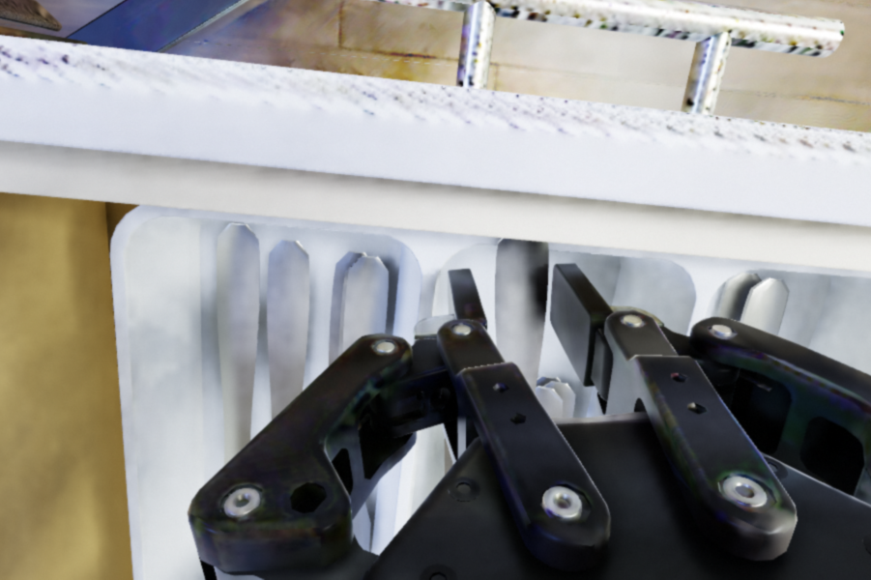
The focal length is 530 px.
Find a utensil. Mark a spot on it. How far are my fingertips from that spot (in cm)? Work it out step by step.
Where the fingertips would meet: at (509, 294), depth ≈ 17.3 cm
Utensil: at (291, 361), depth ≈ 22.9 cm
Forward = object depth - fingertip depth = 22.9 - 17.3 = 5.6 cm
Right of the fingertips ≈ -8.5 cm
Down from the fingertips ≈ 3.1 cm
Straight-line distance = √(forward² + right² + down²) = √(5.6² + (-8.5)² + 3.1²) = 10.6 cm
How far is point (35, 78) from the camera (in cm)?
9.9
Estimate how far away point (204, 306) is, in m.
0.221
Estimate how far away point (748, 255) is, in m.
0.139
